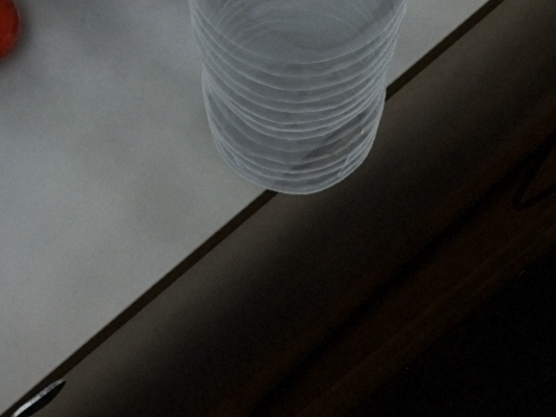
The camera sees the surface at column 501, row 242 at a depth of 1119 mm.
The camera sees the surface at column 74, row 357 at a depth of 480 mm.
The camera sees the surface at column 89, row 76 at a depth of 500 mm.
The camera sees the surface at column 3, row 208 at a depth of 488 mm.
